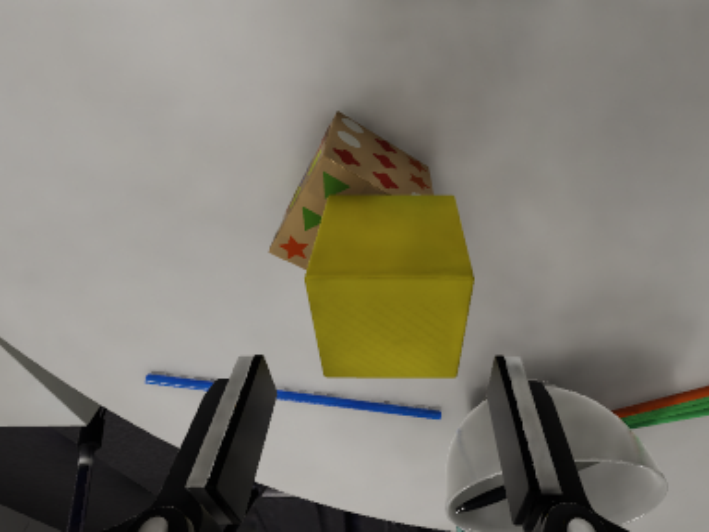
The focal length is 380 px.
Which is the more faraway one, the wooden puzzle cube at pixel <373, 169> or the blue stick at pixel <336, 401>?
The blue stick.

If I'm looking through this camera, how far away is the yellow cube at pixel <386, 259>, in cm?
Roughly 11.4 centimeters.

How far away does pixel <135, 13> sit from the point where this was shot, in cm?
Roughly 16.7 centimeters.

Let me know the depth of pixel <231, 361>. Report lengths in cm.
Roughly 31.3 centimeters.

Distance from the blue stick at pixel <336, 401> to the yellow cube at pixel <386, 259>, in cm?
Roughly 24.7 centimeters.

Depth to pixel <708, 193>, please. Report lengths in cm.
Roughly 18.5 centimeters.

